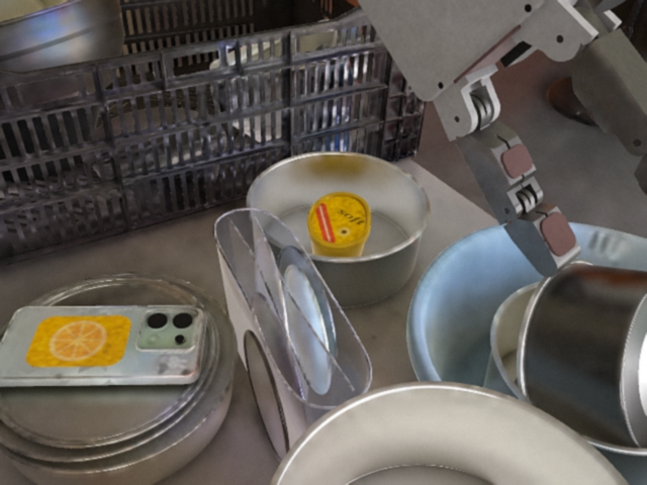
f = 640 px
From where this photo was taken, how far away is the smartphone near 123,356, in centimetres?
50.9 cm.
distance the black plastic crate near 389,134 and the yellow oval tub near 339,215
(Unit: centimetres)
20.0 cm.
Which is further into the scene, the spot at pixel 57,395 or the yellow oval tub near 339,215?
The yellow oval tub near 339,215.
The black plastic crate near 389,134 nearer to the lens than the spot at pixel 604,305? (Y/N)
N.
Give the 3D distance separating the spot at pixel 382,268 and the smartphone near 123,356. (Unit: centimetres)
25.6 cm.
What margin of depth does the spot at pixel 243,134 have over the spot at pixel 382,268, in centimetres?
10.2 cm.
